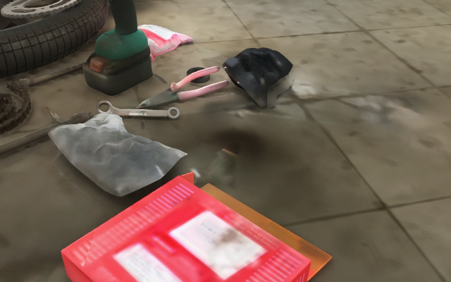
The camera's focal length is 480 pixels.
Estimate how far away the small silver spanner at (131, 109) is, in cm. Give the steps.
True size ≈ 13.7 cm
Edges: (96, 106), (179, 114)
Apparent size = sqrt((179 - 96)^2 + (114 - 106)^2) = 83 px
Depth = focal length * true size / apparent size = 480 * 13.7 / 83 = 79.2 cm
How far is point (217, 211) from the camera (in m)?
0.562
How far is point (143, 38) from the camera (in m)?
0.862
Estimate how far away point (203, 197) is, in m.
0.581
